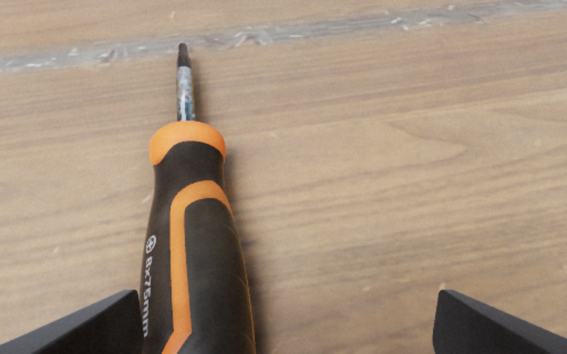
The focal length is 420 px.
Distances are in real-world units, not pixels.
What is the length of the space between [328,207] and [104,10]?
0.646 feet

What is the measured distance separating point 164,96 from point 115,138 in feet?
0.115

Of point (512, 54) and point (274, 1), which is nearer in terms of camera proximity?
point (512, 54)

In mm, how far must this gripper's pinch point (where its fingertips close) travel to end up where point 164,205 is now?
75

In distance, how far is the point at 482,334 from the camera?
7.0cm

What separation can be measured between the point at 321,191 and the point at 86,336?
0.442ft

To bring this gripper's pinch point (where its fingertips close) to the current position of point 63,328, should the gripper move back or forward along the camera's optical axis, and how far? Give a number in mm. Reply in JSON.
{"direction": "back", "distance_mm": 28}

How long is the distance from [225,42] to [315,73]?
0.059 m

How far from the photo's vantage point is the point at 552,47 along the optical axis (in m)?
0.247

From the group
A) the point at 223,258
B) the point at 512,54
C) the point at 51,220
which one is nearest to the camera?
the point at 223,258

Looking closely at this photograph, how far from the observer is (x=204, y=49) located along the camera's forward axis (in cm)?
24.6

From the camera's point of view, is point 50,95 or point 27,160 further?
point 50,95

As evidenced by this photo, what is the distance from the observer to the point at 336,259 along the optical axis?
173 millimetres

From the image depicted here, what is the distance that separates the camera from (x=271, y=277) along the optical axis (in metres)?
0.168

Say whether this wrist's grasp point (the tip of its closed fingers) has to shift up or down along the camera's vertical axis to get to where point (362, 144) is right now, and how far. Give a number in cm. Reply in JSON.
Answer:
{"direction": "up", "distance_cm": 4.6}

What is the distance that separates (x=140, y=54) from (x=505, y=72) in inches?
8.20

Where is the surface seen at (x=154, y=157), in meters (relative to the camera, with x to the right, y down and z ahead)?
(-0.053, -0.008, 0.171)

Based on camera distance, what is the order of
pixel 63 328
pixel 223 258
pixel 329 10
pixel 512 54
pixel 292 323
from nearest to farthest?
pixel 63 328 < pixel 223 258 < pixel 292 323 < pixel 512 54 < pixel 329 10

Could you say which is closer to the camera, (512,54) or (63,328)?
(63,328)

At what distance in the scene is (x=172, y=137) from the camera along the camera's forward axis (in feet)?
0.550

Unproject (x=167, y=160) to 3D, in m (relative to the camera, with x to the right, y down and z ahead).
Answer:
(-0.045, -0.006, 0.164)

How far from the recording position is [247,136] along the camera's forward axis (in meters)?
0.209

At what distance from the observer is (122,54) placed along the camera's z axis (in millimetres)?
243

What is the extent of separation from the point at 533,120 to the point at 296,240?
140 mm

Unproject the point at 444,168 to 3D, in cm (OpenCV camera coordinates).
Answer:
(7.6, -0.4, 19.8)

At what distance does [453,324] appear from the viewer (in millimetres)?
82

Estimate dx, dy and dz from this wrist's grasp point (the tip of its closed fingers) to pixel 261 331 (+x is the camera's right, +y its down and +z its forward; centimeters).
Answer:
(-0.9, 2.8, 6.5)
